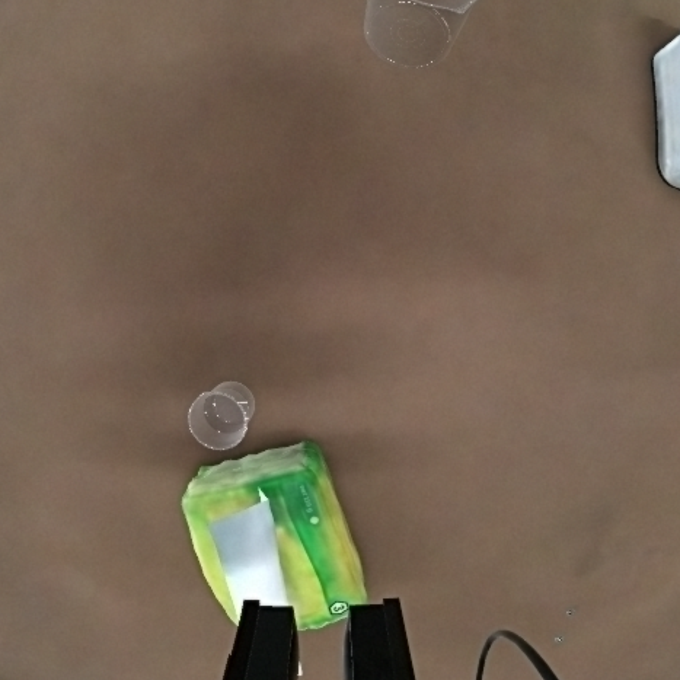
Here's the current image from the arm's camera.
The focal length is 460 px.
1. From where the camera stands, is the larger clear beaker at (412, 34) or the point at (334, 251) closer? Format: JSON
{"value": "larger clear beaker at (412, 34)"}
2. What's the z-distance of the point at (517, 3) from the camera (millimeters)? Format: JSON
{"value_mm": 304}
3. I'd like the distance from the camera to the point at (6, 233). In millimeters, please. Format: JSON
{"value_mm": 311}
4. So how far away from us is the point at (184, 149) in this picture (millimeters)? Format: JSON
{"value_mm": 310}
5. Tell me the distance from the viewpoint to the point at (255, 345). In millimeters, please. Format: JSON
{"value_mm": 327}
